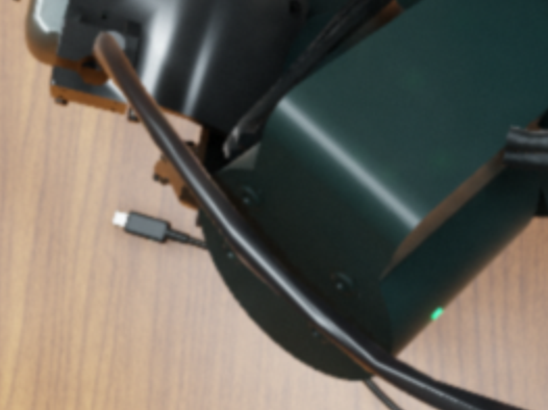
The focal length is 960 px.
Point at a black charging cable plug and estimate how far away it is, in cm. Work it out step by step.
Location: (130, 221)
Edge pixels: (112, 216), (187, 239)
Size in the image = sqrt((187 - 112)^2 + (239 - 216)^2) = 78 px
Actual size ≈ 4.0 cm
Distance = focal length * actual size / size in the image = 960 * 4.0 / 78 = 49.2 cm
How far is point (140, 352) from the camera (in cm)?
47.4
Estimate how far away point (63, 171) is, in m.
0.48
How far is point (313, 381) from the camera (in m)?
0.47
